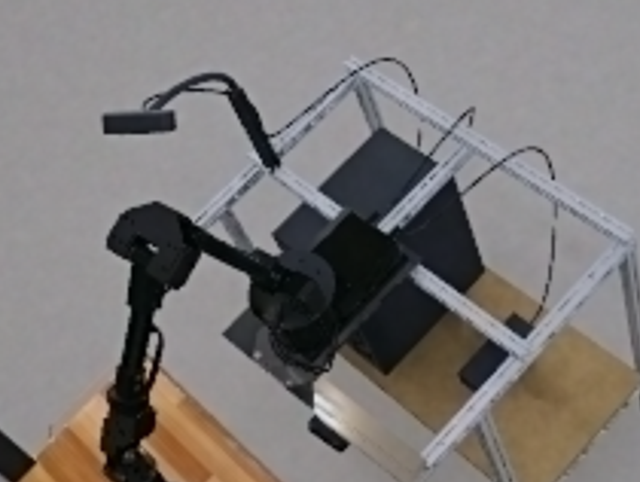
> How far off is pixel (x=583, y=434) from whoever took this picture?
That's 6.4ft.
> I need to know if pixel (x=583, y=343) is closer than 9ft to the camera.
Yes.
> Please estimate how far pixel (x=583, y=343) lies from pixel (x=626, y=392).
My estimate is 0.3ft.
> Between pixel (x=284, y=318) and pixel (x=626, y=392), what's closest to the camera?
Pixel (x=284, y=318) is nearer.
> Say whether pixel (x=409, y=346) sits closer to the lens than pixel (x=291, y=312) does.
No.
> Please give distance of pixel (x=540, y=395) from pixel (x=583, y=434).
It comes to 0.3ft.
